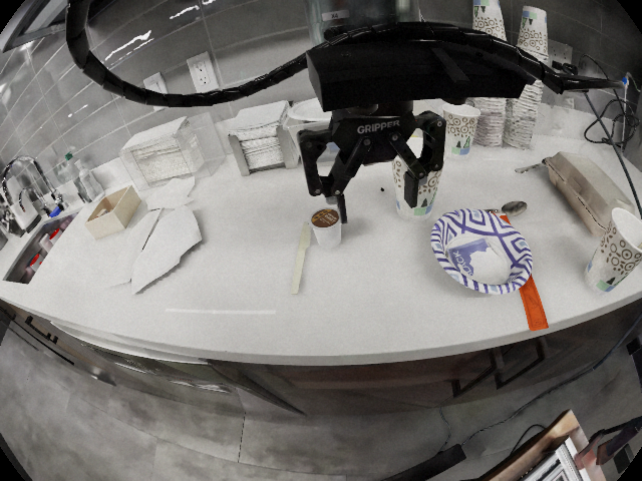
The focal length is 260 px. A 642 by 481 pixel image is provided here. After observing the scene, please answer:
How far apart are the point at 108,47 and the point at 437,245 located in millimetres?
1008

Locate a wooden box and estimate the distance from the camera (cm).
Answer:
(121,209), 55.0 cm

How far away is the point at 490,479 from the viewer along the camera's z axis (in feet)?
0.667

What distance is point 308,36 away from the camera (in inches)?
20.01

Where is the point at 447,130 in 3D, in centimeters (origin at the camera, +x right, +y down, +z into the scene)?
(27.6, -23.9, 49.2)

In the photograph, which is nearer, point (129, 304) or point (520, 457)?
point (520, 457)

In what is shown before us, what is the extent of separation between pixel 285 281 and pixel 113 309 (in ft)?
1.126

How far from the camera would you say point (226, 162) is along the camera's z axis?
2.283ft

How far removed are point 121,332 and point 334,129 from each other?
1.456ft

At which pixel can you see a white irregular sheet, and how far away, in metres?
[153,260], 0.424 metres

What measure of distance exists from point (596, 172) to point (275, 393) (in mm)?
895

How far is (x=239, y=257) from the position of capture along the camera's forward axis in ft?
1.364

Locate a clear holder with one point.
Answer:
(200,150)

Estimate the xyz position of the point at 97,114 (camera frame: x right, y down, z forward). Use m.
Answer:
(-0.790, -0.446, 0.616)

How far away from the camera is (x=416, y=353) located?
0.898 ft

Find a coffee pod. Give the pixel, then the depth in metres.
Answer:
(324, 222), 0.370 metres

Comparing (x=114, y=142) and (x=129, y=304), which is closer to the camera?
(x=129, y=304)

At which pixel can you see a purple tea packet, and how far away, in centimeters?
[471,247], 34.2 centimeters

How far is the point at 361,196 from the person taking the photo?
1.561ft

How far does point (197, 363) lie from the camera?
1.149 ft

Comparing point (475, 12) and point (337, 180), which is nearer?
point (337, 180)

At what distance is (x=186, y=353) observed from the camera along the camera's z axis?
33.1cm
